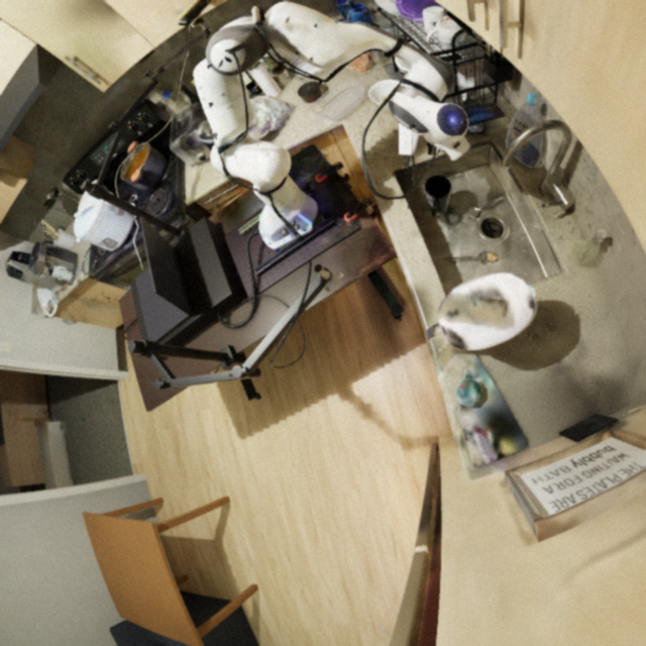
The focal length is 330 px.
the faucet at x=565, y=127 depth estimate: 523mm.
range to the spot at pixel x=512, y=622: 192mm.
Euclidean the faucet at x=565, y=127–the spot at pixel x=607, y=211: 252mm.
the spot at pixel x=632, y=496 depth from viewpoint: 276mm.
the spot at pixel x=348, y=356 range from camera: 1865mm.
